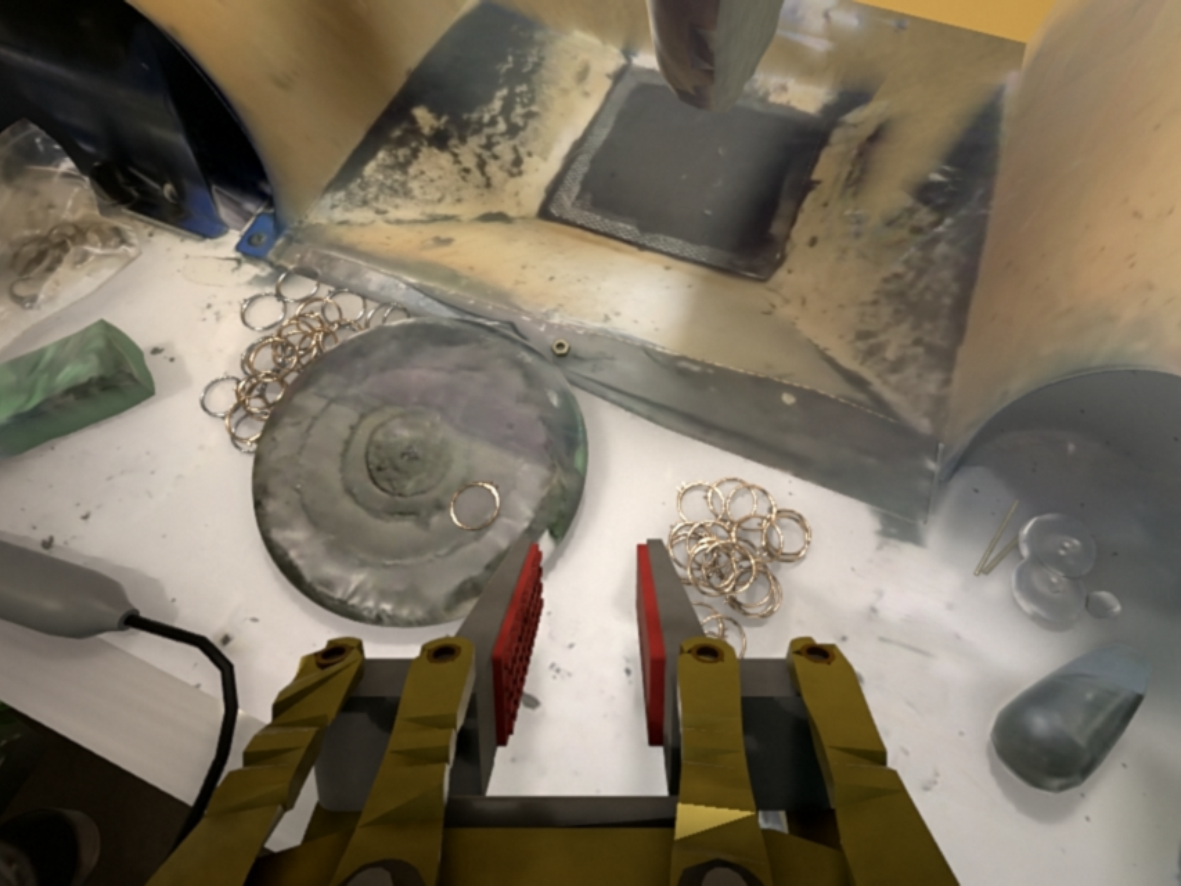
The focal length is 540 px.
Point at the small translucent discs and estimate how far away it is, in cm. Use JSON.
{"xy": [1036, 582], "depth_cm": 20.0}
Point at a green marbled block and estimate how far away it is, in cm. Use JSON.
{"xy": [89, 386], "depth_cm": 21.6}
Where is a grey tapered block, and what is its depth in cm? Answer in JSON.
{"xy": [1046, 717], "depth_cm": 16.9}
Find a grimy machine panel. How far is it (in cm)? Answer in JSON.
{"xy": [890, 202], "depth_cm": 29.6}
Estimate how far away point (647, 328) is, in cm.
25.1
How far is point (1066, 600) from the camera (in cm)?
19.8
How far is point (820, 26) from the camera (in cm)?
33.3
